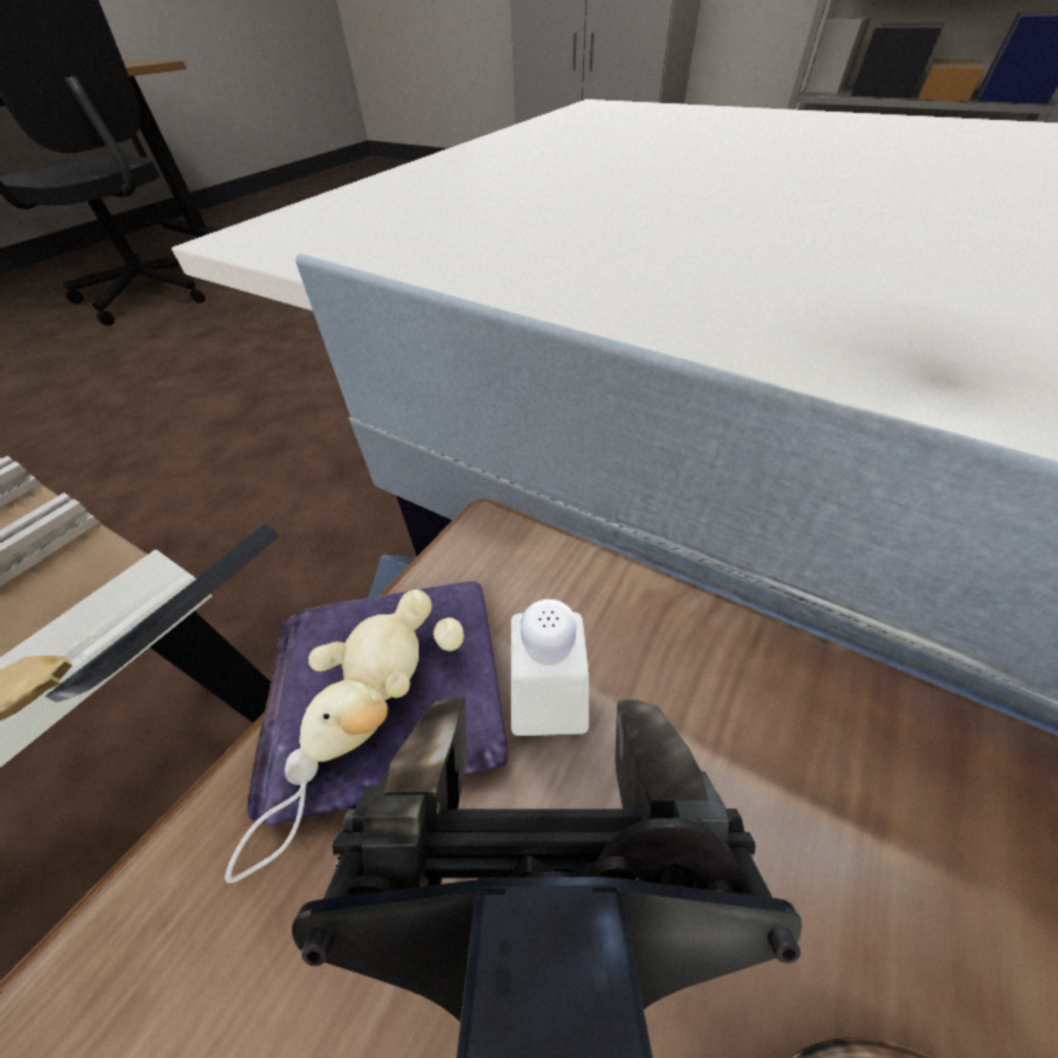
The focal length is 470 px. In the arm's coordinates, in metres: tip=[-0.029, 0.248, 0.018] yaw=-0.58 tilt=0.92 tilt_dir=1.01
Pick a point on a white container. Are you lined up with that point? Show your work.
White container: at (533, 646)
Spot straight below the gripper: (541, 779)
Offset right in the picture: about -0.002 m
Offset up in the picture: about 0.026 m
Picture right, in the arm's axes = (cos(yaw), sin(yaw)) = (cos(-0.58), sin(-0.58)) = (0.836, -0.548)
Picture up, in the arm's axes = (-sin(yaw), cos(yaw)) = (0.548, 0.836)
Move = offset right * picture right + offset up * picture up = -0.002 * (0.836, -0.548) + 0.026 * (0.548, 0.836) = (0.013, 0.023) m
Goal = tip + move = (-0.029, 0.248) + (0.013, 0.023) = (-0.016, 0.271) m
Length of the move = sqrt(0.013^2 + 0.023^2) = 0.026 m
Lined up (within 0.02 m)? 0.026 >= 0.02, so no
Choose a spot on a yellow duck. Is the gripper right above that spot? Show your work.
Yellow duck: at (353, 710)
Spot straight below the gripper: (541, 779)
Offset right in the picture: about -0.073 m
Offset up in the picture: about 0.015 m
Picture right, in the arm's axes = (cos(yaw), sin(yaw)) = (cos(-0.58), sin(-0.58)) = (0.836, -0.548)
Picture up, in the arm's axes = (-sin(yaw), cos(yaw)) = (0.548, 0.836)
Move = offset right * picture right + offset up * picture up = -0.073 * (0.836, -0.548) + 0.015 * (0.548, 0.836) = (-0.053, 0.053) m
Goal = tip + move = (-0.029, 0.248) + (-0.053, 0.053) = (-0.082, 0.301) m
Length of the move = sqrt((-0.053)^2 + 0.053^2) = 0.075 m
Lined up (within 0.02 m)? 0.075 >= 0.02, so no
